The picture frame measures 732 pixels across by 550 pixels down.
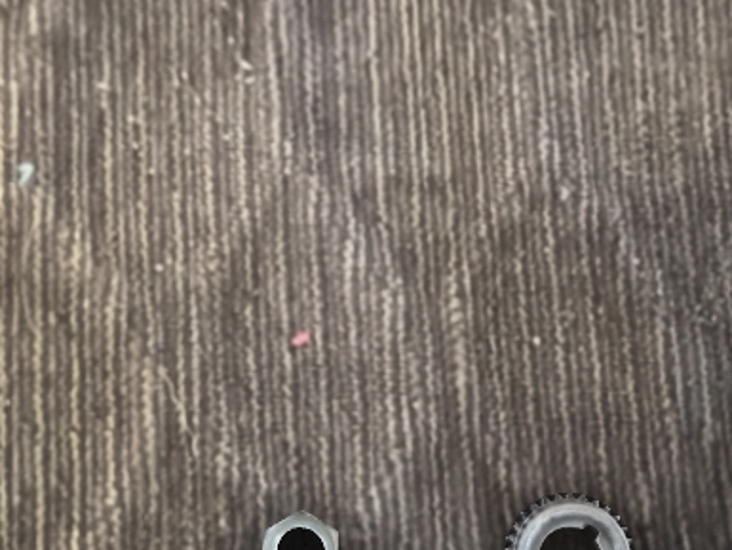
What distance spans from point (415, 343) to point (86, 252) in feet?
0.301

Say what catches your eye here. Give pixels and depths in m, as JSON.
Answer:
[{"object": "small silver gear ring", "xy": [546, 543], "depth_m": 0.338}]

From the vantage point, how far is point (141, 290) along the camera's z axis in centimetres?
35.1

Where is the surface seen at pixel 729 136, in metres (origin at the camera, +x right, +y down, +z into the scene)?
(0.102, -0.039, 0.365)

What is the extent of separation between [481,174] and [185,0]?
97mm

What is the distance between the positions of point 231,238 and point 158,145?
0.108 ft

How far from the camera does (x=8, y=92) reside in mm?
355

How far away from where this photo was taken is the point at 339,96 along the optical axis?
36.1 cm

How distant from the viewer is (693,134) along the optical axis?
0.365 metres

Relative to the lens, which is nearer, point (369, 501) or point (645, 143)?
point (369, 501)

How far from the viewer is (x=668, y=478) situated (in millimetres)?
348

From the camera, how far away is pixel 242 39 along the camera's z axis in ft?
1.201

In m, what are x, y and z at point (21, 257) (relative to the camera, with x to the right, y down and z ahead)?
(-0.091, -0.005, 0.345)

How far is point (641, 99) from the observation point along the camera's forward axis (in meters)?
0.367

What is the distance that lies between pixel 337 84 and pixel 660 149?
0.303 feet

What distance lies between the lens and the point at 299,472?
1.134ft
